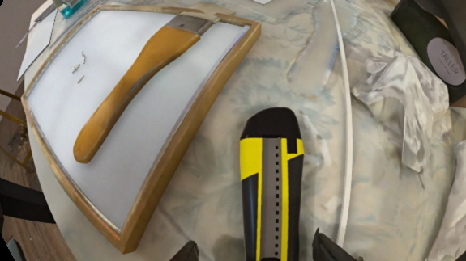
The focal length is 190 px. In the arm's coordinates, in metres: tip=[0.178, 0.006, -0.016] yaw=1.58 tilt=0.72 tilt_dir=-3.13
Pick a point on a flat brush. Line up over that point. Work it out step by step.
Flat brush: at (87, 147)
Going straight down, the gripper lands at: (255, 243)
Error right in the picture ≈ -0.127 m
Error up in the picture ≈ 0.054 m
Picture right, in the arm's axes = (cos(yaw), sin(yaw)) = (cos(1.58), sin(1.58)) = (-0.009, 1.000)
Picture up, in the arm's axes = (-sin(yaw), cos(yaw)) = (-1.000, -0.009)
Move = error right · picture right + error up · picture up = -0.127 · (-0.009, 1.000) + 0.054 · (-1.000, -0.009) = (-0.053, -0.127) m
New position = tip + move = (0.178, 0.006) + (-0.053, -0.127) = (0.125, -0.121) m
Distance to move = √((-0.053)² + (-0.127)²) = 0.138 m
Lined up already (within 0.02 m)? 0.138 ≥ 0.02, so no
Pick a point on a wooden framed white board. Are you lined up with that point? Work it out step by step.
Wooden framed white board: at (199, 104)
Going straight down, the gripper lands at: (255, 243)
Error right in the picture ≈ -0.034 m
Error up in the picture ≈ 0.086 m
Picture right, in the arm's axes = (cos(yaw), sin(yaw)) = (cos(1.58), sin(1.58)) = (-0.009, 1.000)
Picture up, in the arm's axes = (-sin(yaw), cos(yaw)) = (-1.000, -0.009)
Move = error right · picture right + error up · picture up = -0.034 · (-0.009, 1.000) + 0.086 · (-1.000, -0.009) = (-0.086, -0.035) m
New position = tip + move = (0.178, 0.006) + (-0.086, -0.035) = (0.092, -0.029) m
Distance to move = √((-0.086)² + (-0.035)²) = 0.093 m
Lined up (within 0.02 m)? 0.093 ≥ 0.02, so no
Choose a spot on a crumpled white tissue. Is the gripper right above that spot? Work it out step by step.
Crumpled white tissue: at (394, 80)
Going straight down, the gripper lands at: (255, 243)
Error right in the picture ≈ 0.093 m
Error up in the picture ≈ 0.086 m
Picture right, in the arm's axes = (cos(yaw), sin(yaw)) = (cos(1.58), sin(1.58)) = (-0.009, 1.000)
Picture up, in the arm's axes = (-sin(yaw), cos(yaw)) = (-1.000, -0.009)
Move = error right · picture right + error up · picture up = 0.093 · (-0.009, 1.000) + 0.086 · (-1.000, -0.009) = (-0.087, 0.092) m
New position = tip + move = (0.178, 0.006) + (-0.087, 0.092) = (0.091, 0.098) m
Distance to move = √((-0.087)² + 0.092²) = 0.127 m
Lined up (within 0.02 m)? 0.127 ≥ 0.02, so no
